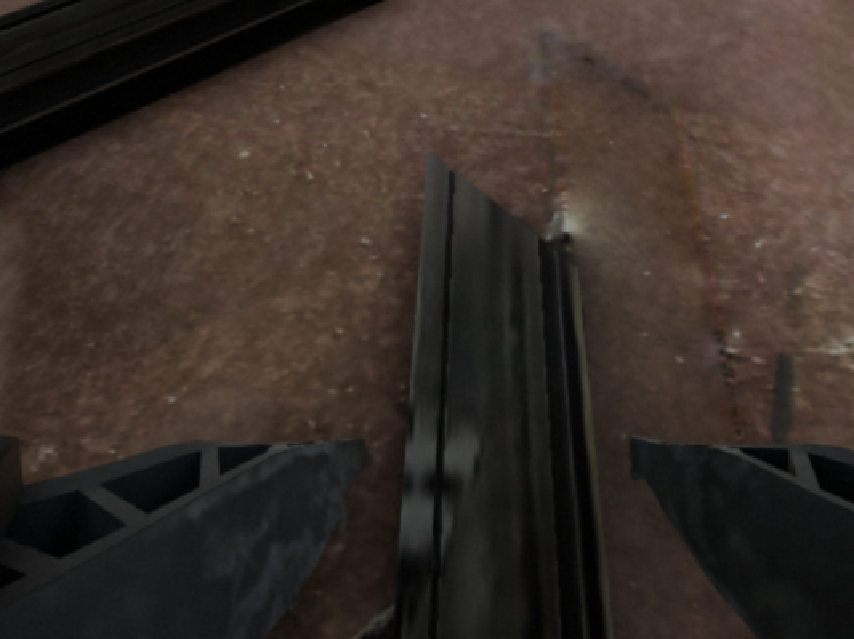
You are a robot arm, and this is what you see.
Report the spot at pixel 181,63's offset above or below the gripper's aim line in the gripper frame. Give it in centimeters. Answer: The TCP, moving up or down in gripper coordinates to center on the spot at pixel 181,63, needs to go 14.6 cm up.
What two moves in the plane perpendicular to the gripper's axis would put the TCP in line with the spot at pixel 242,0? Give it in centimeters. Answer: Aligning the claw with the spot at pixel 242,0 in gripper coordinates takes 10.3 cm to the left and 16.9 cm up.
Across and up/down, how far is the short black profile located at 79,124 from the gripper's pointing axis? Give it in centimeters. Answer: Shift 16.7 cm to the left and 11.7 cm up.
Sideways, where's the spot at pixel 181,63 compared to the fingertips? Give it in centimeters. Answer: Probably 13.0 cm to the left.
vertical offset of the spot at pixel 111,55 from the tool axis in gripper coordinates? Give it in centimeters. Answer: In the end effector's frame, the vertical correction needed to align with the spot at pixel 111,55 is 13.9 cm up.
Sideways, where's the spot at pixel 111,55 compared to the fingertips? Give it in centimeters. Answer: Probably 14.5 cm to the left.
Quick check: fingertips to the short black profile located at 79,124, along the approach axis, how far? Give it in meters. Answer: 0.067 m or so.
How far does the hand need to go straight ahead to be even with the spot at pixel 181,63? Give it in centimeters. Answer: 7.4 cm forward.
